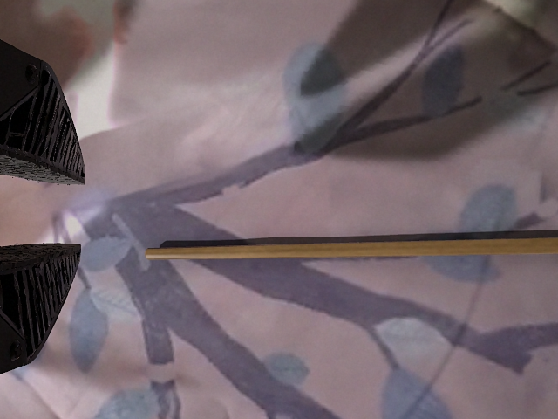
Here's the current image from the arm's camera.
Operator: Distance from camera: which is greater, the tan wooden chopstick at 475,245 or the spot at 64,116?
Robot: the tan wooden chopstick at 475,245
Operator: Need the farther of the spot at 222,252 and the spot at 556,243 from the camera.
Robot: the spot at 222,252
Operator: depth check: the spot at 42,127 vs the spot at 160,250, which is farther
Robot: the spot at 160,250
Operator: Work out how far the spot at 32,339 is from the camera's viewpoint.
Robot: about 0.152 meters
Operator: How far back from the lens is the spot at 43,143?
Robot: about 0.154 meters
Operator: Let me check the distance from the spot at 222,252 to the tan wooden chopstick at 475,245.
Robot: about 0.100 meters
